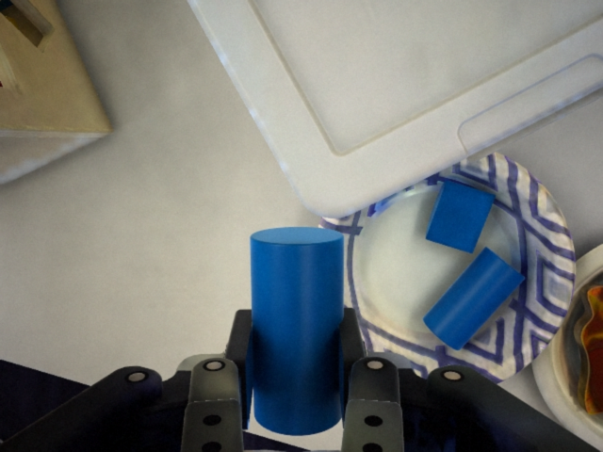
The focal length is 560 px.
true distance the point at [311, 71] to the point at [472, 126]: 0.070 metres
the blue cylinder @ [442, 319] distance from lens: 0.337 metres
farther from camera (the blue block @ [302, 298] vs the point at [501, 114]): The point at [501, 114]
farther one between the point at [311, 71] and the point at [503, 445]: The point at [311, 71]
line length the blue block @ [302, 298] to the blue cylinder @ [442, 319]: 0.197 metres
